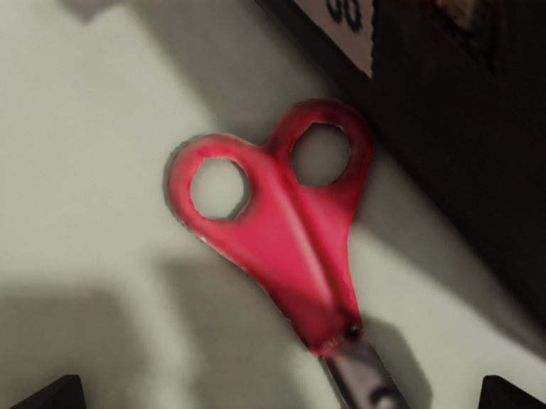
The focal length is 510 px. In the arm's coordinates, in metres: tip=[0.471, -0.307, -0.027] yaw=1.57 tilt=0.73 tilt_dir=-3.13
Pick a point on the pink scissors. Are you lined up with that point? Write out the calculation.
Pink scissors: at (302, 272)
Spot straight below the gripper: (281, 396)
Error right in the picture ≈ 0.006 m
Error up in the picture ≈ 0.030 m
Picture right, in the arm's axes = (cos(yaw), sin(yaw)) = (cos(1.57), sin(1.57)) = (0.001, 1.000)
Picture up, in the arm's axes = (-sin(yaw), cos(yaw)) = (-1.000, 0.001)
Move = error right * picture right + error up * picture up = 0.006 * (0.001, 1.000) + 0.030 * (-1.000, 0.001) = (-0.030, 0.006) m
New position = tip + move = (0.471, -0.307) + (-0.030, 0.006) = (0.441, -0.301) m
Length of the move = sqrt((-0.030)^2 + 0.006^2) = 0.031 m
Lined up (within 0.02 m)? 0.031 >= 0.02, so no
